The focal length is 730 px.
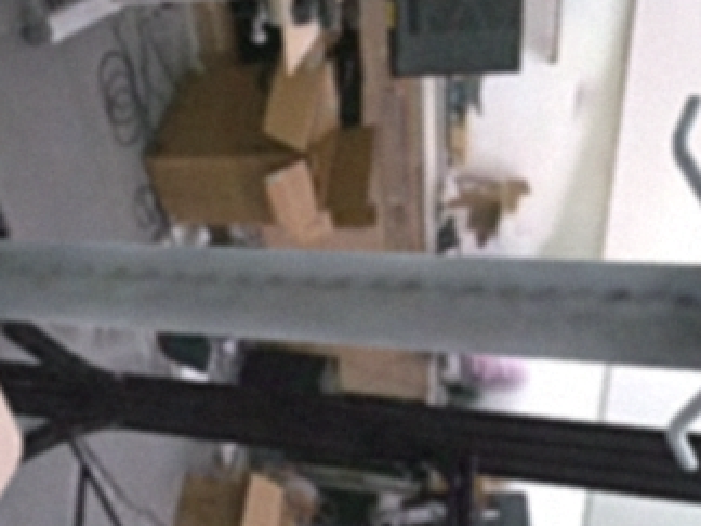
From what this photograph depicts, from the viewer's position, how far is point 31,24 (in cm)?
154.6

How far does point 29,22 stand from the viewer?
1.541 m

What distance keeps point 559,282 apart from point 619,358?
16 mm

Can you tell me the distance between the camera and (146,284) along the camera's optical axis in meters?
0.147

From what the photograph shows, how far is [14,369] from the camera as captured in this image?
145.1 cm

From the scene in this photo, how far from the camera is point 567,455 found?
125.4 cm

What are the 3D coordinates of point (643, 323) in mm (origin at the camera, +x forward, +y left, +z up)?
(133, -47, -9)

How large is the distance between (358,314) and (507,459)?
3.957ft

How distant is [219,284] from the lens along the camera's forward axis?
0.474 feet

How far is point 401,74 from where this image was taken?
183.6 centimetres

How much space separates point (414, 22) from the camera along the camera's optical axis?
175.8cm

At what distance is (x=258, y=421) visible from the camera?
1325 mm

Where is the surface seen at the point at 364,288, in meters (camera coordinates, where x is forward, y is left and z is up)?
(0.140, -0.002, -0.004)

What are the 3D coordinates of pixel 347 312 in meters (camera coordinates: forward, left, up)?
(0.141, 0.002, -0.009)
